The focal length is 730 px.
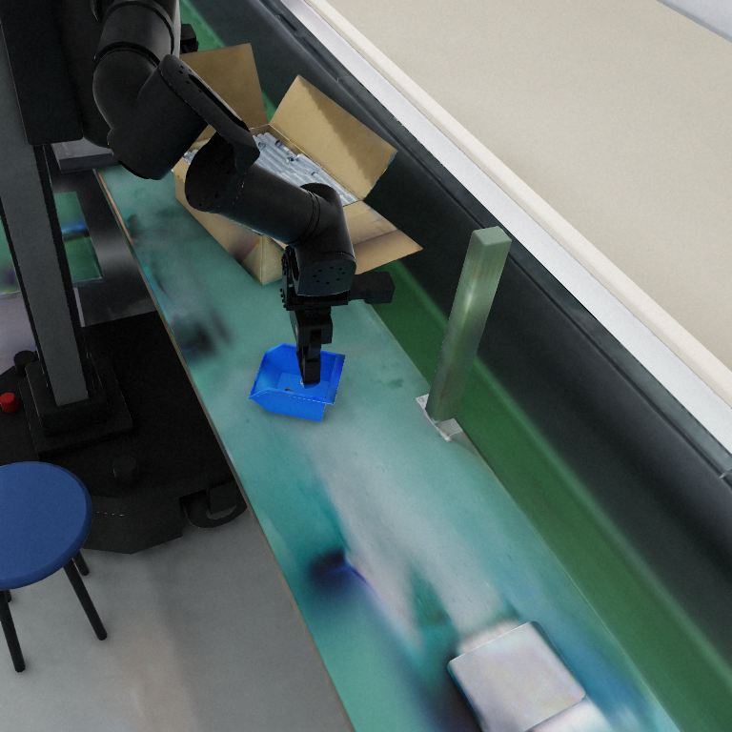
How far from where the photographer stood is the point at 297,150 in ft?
5.354

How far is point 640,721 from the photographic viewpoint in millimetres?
968

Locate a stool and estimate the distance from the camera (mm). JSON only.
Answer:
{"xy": [30, 532], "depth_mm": 1393}

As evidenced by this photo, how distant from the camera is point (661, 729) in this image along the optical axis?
3.164 feet

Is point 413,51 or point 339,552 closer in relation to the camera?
point 339,552

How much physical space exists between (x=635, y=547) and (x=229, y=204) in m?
0.829

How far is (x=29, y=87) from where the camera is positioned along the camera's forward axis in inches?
45.01

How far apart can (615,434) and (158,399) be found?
109.9 centimetres

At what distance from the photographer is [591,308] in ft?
3.041

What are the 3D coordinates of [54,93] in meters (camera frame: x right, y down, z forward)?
(-0.497, -0.435, 1.168)

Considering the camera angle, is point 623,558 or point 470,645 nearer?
point 470,645

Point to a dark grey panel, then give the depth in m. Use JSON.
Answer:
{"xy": [704, 447], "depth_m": 1.321}

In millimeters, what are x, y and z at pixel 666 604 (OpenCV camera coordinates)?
(457, 362, 1110)

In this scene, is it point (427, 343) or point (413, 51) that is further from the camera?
point (427, 343)

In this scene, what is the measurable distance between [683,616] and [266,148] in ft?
4.078

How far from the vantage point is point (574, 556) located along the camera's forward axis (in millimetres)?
1150

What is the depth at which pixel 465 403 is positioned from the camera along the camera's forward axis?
53.10 inches

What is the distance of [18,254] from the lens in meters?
1.348

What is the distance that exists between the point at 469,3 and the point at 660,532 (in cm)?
109.5
